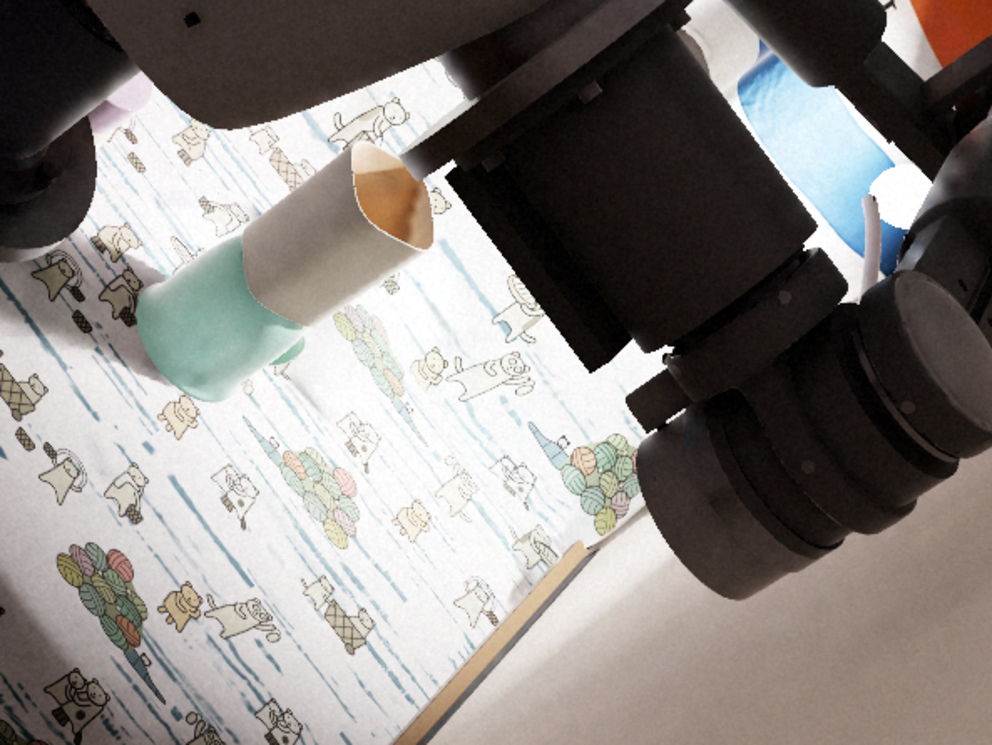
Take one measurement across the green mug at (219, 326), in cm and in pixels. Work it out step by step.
Actual size ≈ 8.1 cm
Edges: (182, 267), (250, 376)
Size in the image = √((250 - 182)² + (376 - 267)²) = 128 px
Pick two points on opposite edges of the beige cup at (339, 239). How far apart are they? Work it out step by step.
Actual size ≈ 7.9 cm
Edges: (297, 185), (375, 286)
Size in the image = √((375 - 297)² + (286 - 185)²) = 128 px
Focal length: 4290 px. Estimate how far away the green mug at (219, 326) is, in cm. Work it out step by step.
Depth = focal length × actual size / size in the image = 4290 × 8.1 / 128 = 271.5 cm
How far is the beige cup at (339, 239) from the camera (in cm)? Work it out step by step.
Depth = focal length × actual size / size in the image = 4290 × 7.9 / 128 = 264.8 cm
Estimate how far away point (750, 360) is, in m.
2.003
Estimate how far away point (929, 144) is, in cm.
232.6
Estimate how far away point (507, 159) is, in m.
2.021
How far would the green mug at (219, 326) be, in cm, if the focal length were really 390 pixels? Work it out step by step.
Depth = focal length × actual size / size in the image = 390 × 8.1 / 128 = 24.7 cm
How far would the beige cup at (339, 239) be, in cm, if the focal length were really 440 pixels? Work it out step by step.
Depth = focal length × actual size / size in the image = 440 × 7.9 / 128 = 27.2 cm
